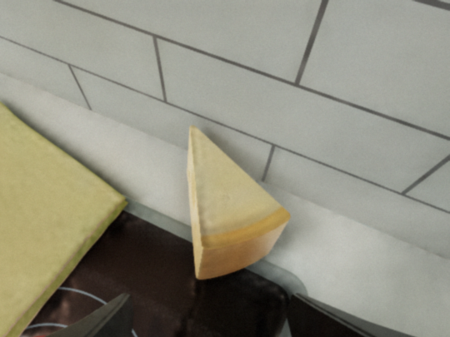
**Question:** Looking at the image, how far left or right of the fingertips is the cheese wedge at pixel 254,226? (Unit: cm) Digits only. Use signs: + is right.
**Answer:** +1.6

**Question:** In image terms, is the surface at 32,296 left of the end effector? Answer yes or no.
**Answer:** yes

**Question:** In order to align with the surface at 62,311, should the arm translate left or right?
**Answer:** left

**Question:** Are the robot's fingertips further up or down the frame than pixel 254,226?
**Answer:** down

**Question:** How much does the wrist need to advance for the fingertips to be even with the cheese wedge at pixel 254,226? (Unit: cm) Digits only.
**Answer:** 2.3

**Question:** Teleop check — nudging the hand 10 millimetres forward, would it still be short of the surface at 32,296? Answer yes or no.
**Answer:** yes

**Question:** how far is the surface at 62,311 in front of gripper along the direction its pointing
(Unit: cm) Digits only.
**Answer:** 2.0

